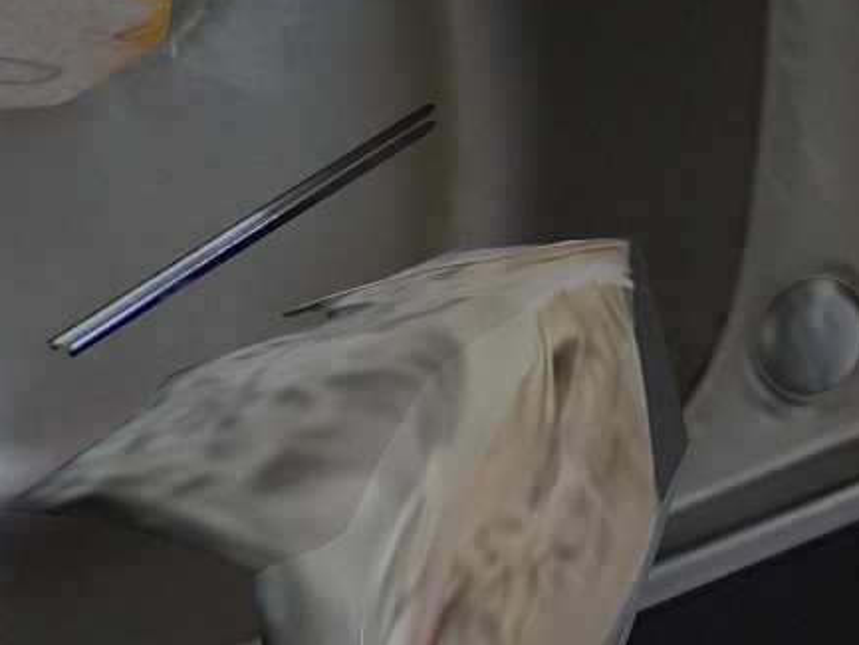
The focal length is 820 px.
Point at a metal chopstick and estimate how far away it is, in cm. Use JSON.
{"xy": [324, 189], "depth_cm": 38.7}
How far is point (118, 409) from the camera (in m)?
0.389
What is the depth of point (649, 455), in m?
0.188
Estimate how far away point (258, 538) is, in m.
0.090
